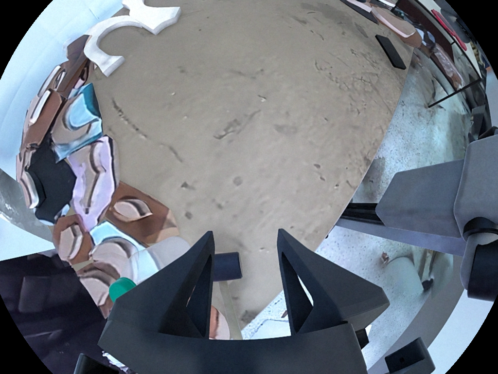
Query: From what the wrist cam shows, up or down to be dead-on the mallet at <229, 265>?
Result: Down.
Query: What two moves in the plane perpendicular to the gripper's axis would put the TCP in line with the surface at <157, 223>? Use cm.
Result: Left: 19.0 centimeters and down: 16.0 centimeters.
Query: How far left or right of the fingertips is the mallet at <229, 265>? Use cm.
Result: Left: 2.8 centimeters.
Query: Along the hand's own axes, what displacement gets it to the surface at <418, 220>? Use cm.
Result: Right: 38.9 centimeters, down: 11.9 centimeters and forward: 12.0 centimeters.
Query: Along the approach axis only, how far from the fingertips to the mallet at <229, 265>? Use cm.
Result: About 13.4 centimeters.
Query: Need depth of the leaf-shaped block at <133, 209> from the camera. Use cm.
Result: About 34.7 centimeters.
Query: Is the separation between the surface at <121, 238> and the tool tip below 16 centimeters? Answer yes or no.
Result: No.
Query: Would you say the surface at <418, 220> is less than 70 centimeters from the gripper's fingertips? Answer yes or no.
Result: Yes.
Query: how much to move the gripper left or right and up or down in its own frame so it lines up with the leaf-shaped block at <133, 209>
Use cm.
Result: Left: 23.7 centimeters and down: 12.0 centimeters.
